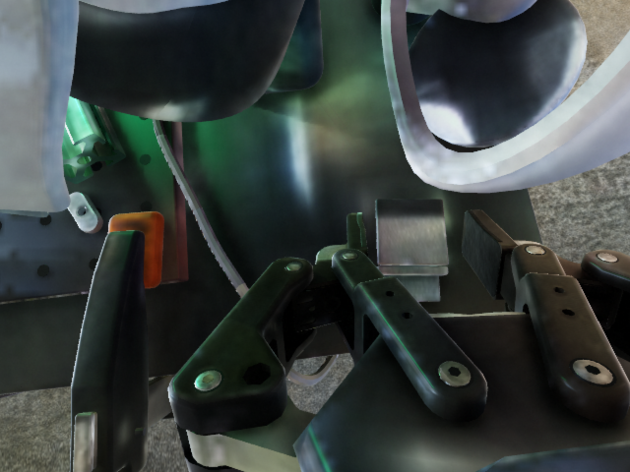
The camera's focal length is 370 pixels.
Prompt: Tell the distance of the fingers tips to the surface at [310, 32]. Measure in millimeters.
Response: 97 millimeters

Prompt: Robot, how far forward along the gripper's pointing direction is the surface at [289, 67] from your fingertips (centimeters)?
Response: 3.8 centimeters

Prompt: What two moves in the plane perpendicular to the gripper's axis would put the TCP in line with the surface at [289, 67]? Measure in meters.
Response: 0.057 meters left / 0.068 meters up

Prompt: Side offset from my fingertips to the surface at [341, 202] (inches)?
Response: 1.2 inches left

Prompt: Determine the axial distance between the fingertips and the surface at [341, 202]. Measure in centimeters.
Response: 2.7 centimeters

